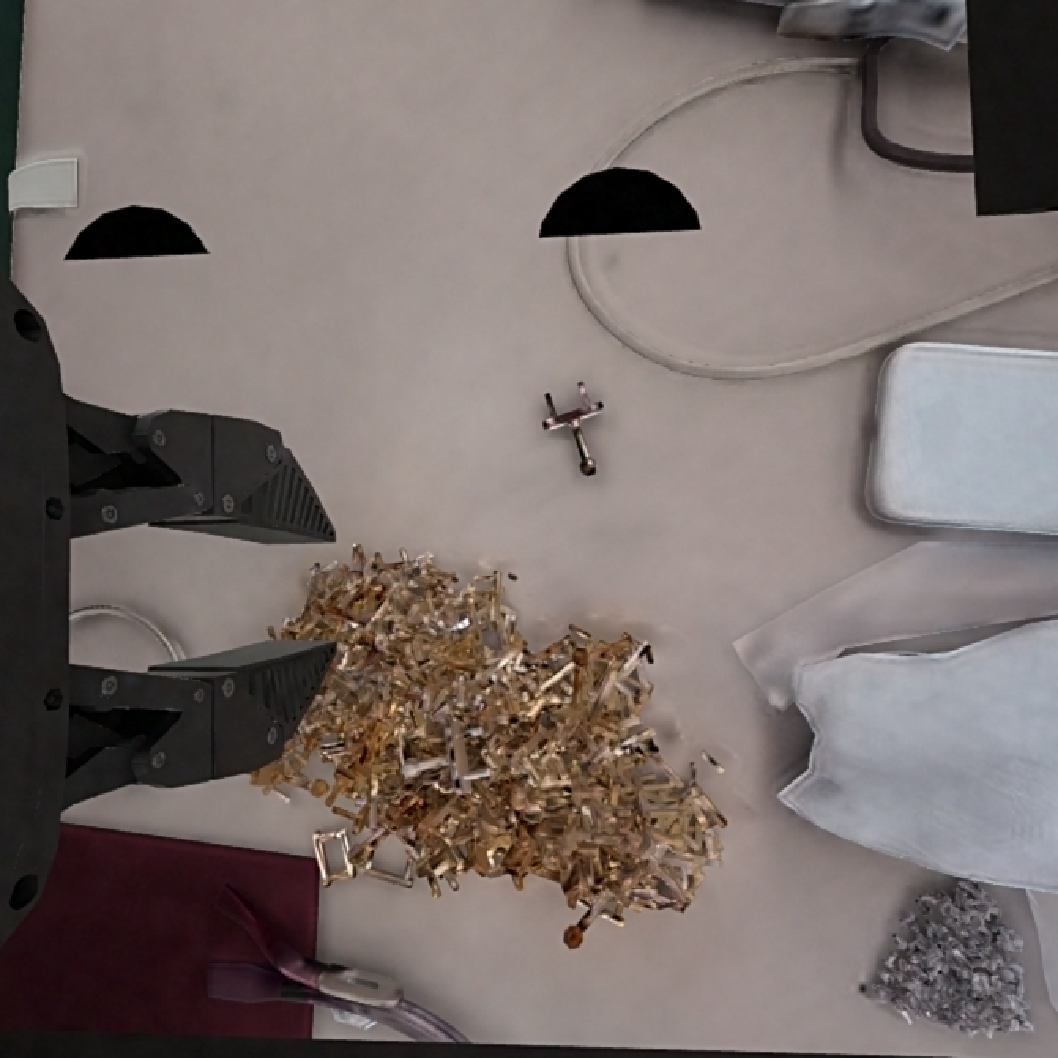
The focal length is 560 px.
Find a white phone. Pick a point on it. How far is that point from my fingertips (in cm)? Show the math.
Where the fingertips would meet: pixel (300, 592), depth ~ 20.8 cm
White phone: pixel (1024, 439), depth ~ 22.0 cm
Forward = object depth - fingertip depth = 22.0 - 20.8 = 1.2 cm
Right of the fingertips ~ 27.8 cm
Down from the fingertips ~ -5.9 cm
Total distance = sqrt(forward**2 + right**2 + down**2) = sqrt(1.2**2 + 27.8**2 + (-5.9)**2) = 28.4 cm
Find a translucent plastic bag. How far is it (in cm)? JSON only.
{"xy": [899, 609], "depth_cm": 22.8}
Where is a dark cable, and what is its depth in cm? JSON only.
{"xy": [937, 163], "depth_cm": 21.3}
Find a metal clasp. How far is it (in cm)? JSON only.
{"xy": [585, 469], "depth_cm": 24.1}
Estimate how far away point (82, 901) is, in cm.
26.6
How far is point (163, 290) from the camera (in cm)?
27.3
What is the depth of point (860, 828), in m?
0.208
